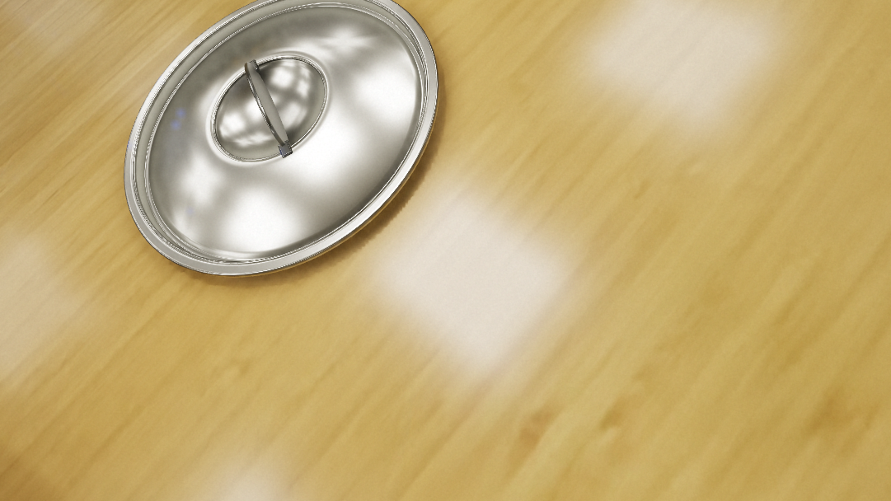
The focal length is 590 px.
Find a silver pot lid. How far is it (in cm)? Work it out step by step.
Location: (354, 85)
Endpoints: (142, 235), (421, 26)
Size in the image = √((421 − 142)² + (235 − 26)²) = 349 px
True size ≈ 12.0 cm
Depth = focal length × true size / size in the image = 590 × 12.0 / 349 = 20.3 cm
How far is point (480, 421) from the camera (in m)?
0.146
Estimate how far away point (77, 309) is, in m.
0.200
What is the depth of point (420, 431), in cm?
14.9
